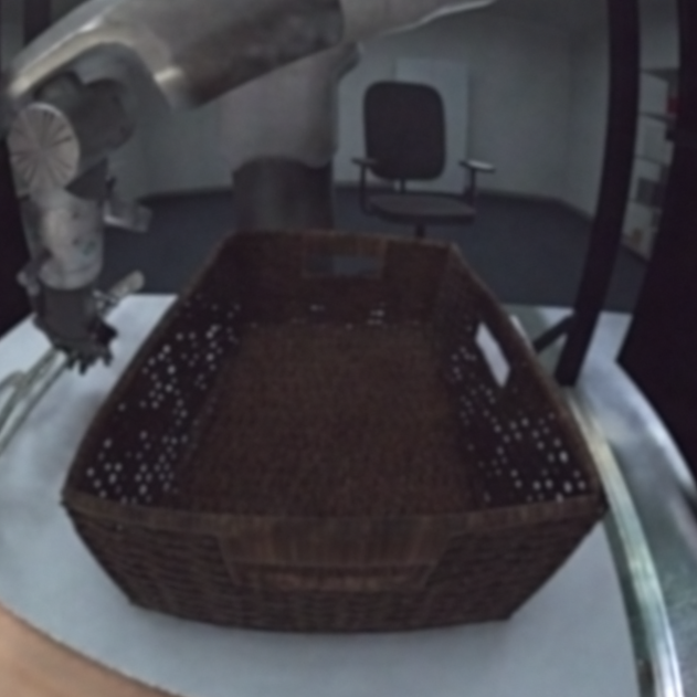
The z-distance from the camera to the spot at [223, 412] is 343 mm.
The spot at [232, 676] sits 160 mm from the camera.
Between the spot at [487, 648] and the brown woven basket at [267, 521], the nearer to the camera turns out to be the brown woven basket at [267, 521].
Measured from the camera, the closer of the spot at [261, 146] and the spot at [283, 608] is the spot at [283, 608].
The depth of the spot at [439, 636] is 187 mm.
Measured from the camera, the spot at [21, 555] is 195 mm away.
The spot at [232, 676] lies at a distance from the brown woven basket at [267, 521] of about 127 mm.
